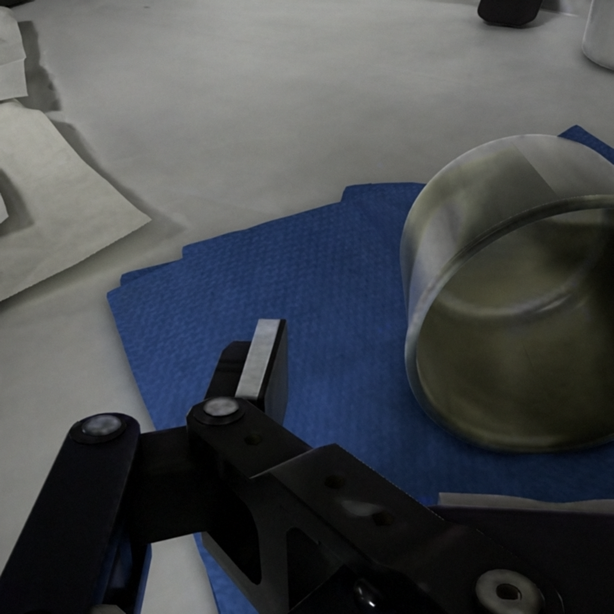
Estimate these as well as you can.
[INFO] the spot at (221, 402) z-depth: 11.2 cm.
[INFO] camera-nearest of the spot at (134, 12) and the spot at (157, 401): The spot at (157, 401).
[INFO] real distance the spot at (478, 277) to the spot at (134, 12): 46.0 cm.
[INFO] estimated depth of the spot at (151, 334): 24.6 cm.
